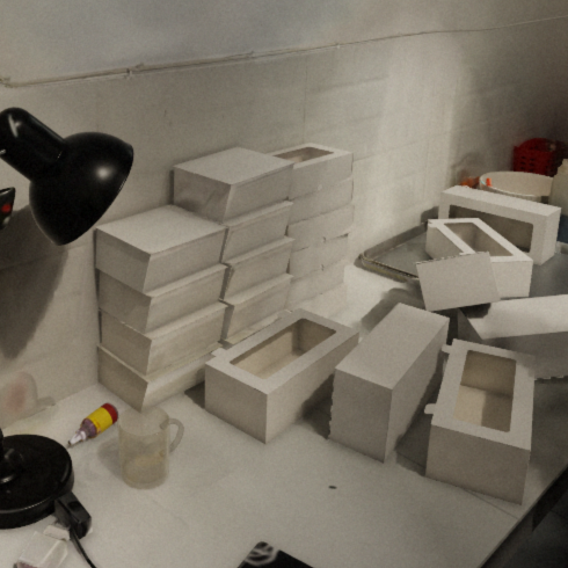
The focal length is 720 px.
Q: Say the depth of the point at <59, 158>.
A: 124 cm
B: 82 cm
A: B: 82 cm
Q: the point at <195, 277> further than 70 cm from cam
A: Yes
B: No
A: A: Yes
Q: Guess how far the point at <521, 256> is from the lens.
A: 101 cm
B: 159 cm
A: B: 159 cm
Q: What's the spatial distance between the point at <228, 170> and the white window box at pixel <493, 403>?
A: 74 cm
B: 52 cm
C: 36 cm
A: B: 52 cm
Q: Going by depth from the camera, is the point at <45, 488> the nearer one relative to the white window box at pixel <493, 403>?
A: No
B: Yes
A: B: Yes
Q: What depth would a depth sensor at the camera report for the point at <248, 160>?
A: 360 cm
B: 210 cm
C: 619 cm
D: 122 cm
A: D: 122 cm
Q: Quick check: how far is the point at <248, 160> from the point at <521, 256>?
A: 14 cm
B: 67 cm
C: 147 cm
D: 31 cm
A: B: 67 cm
